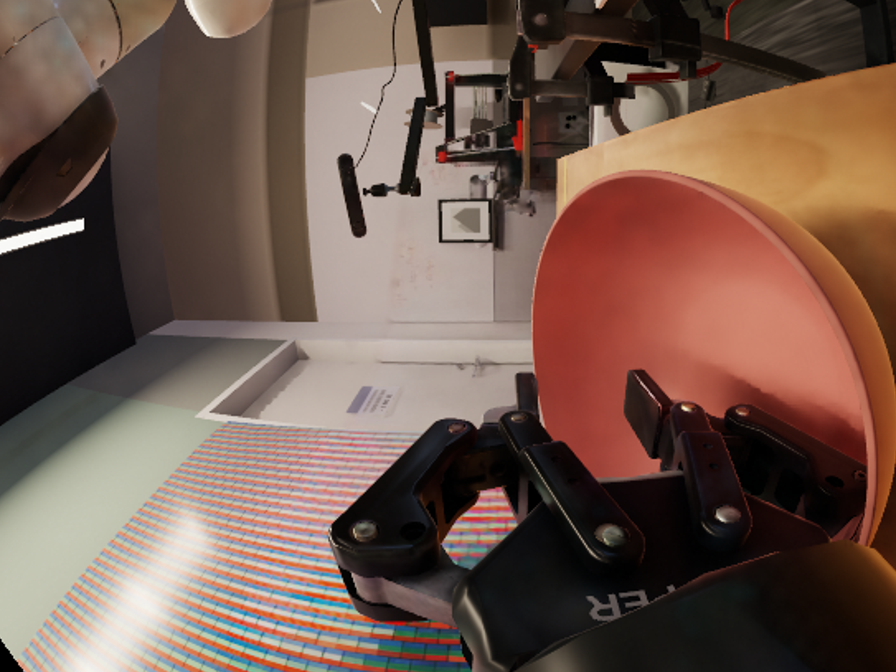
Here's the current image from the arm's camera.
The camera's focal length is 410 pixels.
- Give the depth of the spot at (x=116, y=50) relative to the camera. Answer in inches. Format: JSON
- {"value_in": 7.7}
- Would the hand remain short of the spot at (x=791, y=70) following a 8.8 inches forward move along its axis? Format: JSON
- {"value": false}
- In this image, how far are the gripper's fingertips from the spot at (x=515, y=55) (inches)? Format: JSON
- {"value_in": 15.8}
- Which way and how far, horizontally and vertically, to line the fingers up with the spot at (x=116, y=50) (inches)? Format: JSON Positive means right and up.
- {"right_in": -14.4, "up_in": 9.7}
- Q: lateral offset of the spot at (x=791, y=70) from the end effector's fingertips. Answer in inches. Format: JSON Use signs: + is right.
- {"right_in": 7.3}
